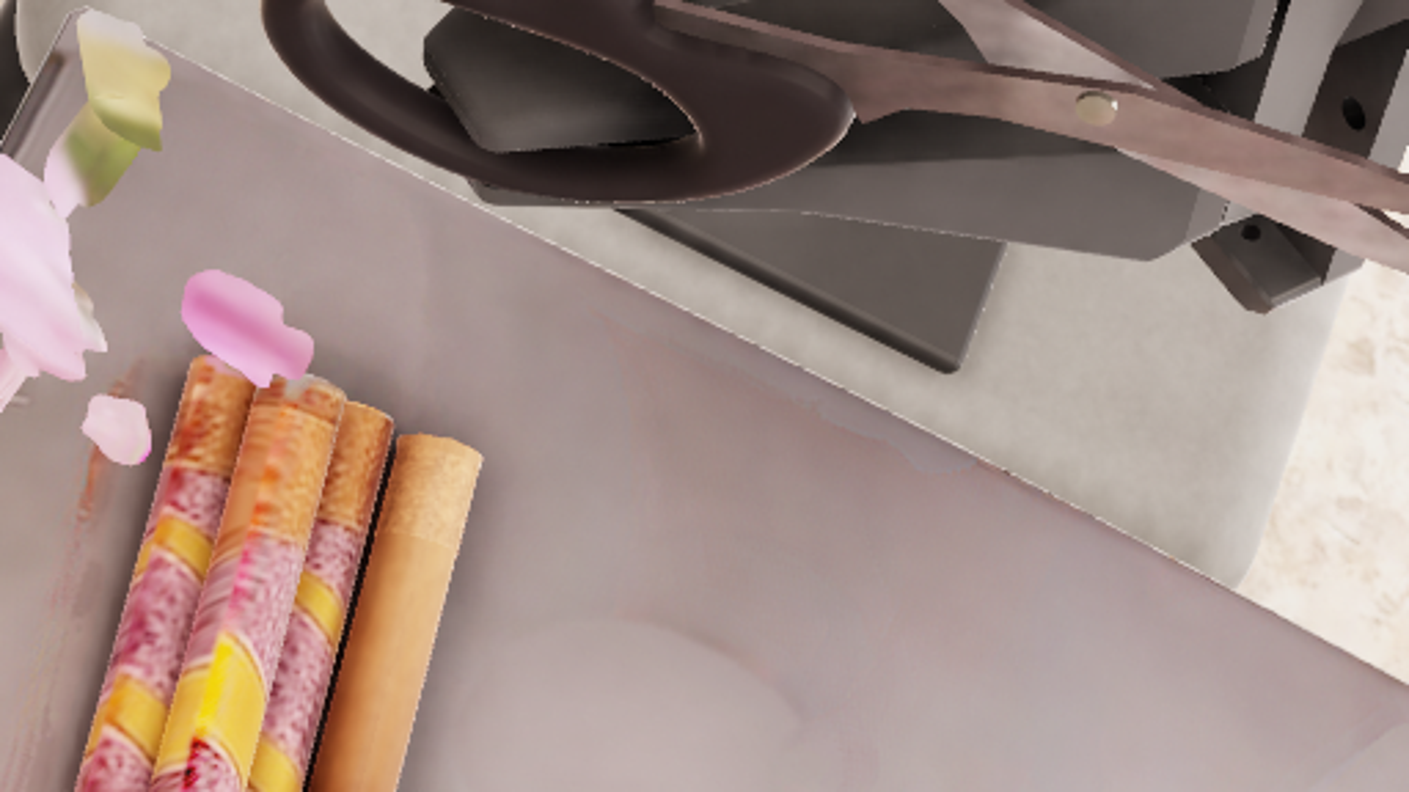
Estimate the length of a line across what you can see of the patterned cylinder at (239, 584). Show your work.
Physical span ≈ 1.8 cm
Opposite edges: (206, 576), (294, 599)
Span in the image = √((294 − 206)² + (599 − 576)²) = 91 px
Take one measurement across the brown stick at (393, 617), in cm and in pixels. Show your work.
Physical span ≈ 1.8 cm
Opposite edges: (355, 608), (437, 629)
Span in the image = √((437 − 355)² + (629 − 608)²) = 85 px
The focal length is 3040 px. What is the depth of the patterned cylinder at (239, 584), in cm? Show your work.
Distance = focal length × physical span / span in the image = 3040 × 1.8 / 91 = 60.1 cm
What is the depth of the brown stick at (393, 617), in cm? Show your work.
Distance = focal length × physical span / span in the image = 3040 × 1.8 / 85 = 64.4 cm
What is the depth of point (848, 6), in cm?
29.1
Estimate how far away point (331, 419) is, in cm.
62.8
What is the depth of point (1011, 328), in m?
1.046
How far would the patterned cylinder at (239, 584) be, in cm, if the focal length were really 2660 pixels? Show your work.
Distance = focal length × physical span / span in the image = 2660 × 1.8 / 91 = 52.6 cm
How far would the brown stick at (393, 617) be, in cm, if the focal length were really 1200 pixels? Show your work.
Distance = focal length × physical span / span in the image = 1200 × 1.8 / 85 = 25.4 cm
